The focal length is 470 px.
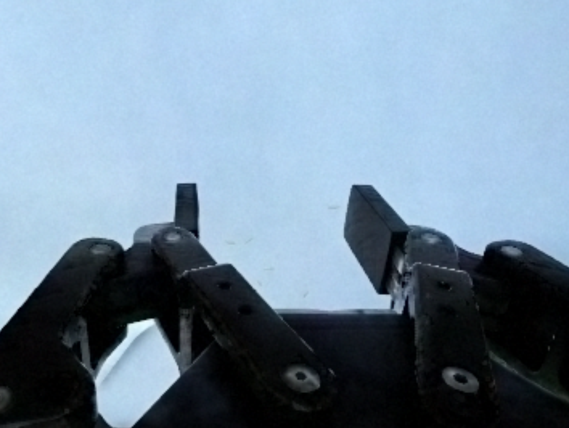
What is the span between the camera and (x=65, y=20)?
0.236 m

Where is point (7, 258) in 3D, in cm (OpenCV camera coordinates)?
(-19.1, 3.1, 29.7)

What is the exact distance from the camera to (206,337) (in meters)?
0.104

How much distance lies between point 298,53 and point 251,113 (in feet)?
0.138

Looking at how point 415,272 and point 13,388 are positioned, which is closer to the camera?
point 13,388

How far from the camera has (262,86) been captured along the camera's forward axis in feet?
0.898

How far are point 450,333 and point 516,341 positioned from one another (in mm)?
55

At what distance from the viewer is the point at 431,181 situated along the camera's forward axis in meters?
0.324

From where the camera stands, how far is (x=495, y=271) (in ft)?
0.434

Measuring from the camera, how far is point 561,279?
124 millimetres

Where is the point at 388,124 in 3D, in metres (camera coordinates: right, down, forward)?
(0.060, -0.054, 0.300)

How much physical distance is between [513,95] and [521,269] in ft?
0.689

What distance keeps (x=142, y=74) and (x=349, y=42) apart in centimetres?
11.8

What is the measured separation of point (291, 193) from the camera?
311 mm

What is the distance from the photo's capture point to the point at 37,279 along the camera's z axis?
309 mm

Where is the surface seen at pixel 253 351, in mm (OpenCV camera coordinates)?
(-6, 23, 81)

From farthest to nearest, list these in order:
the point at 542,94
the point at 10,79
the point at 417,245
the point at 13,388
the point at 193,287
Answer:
the point at 542,94, the point at 10,79, the point at 417,245, the point at 193,287, the point at 13,388

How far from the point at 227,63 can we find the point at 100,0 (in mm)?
77

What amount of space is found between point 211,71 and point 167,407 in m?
0.221

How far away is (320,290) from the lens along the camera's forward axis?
1.156 feet

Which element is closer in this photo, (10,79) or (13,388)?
(13,388)

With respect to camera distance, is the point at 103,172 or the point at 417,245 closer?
the point at 417,245

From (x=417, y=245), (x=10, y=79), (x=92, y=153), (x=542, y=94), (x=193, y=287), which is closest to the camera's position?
(x=193, y=287)
